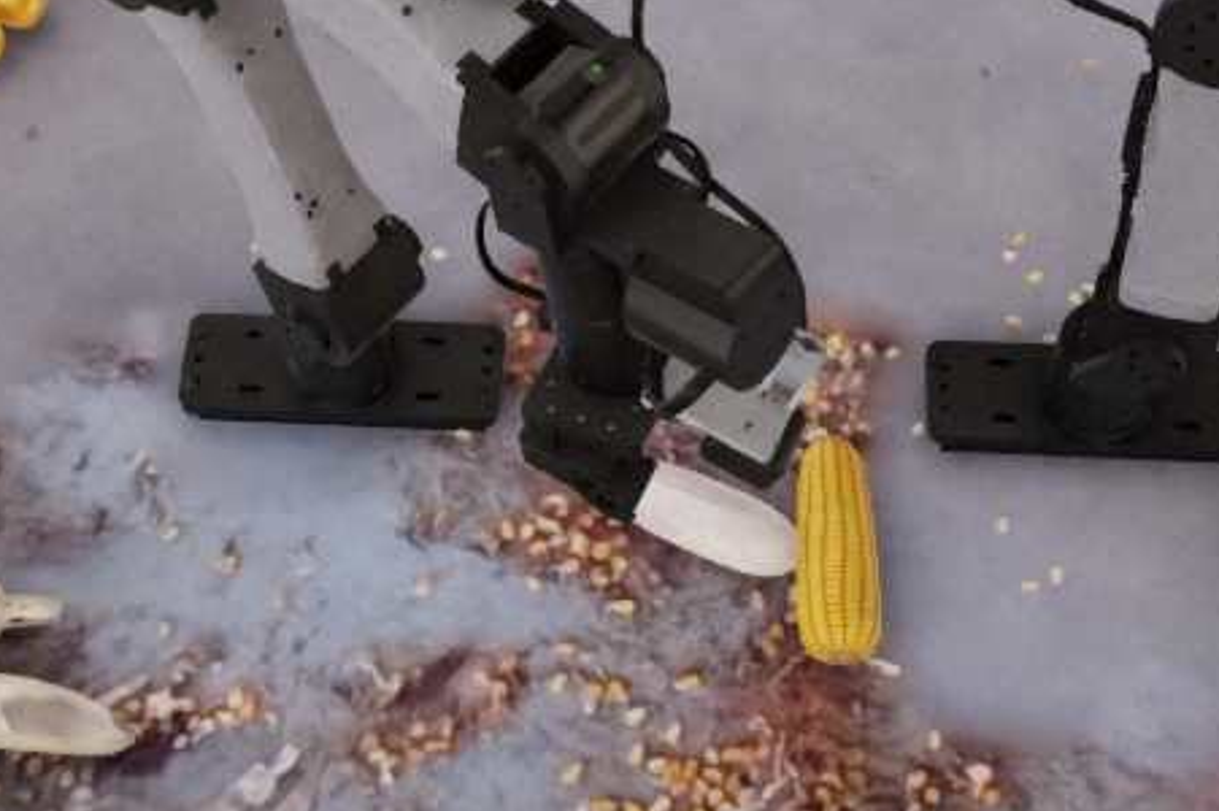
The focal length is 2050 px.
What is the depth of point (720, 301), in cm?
86.6
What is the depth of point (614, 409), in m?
0.990
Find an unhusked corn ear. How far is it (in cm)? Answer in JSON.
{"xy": [733, 525], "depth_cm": 118.5}
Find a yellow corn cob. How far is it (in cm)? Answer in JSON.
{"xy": [836, 496], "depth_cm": 119.3}
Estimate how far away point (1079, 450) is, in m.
1.240
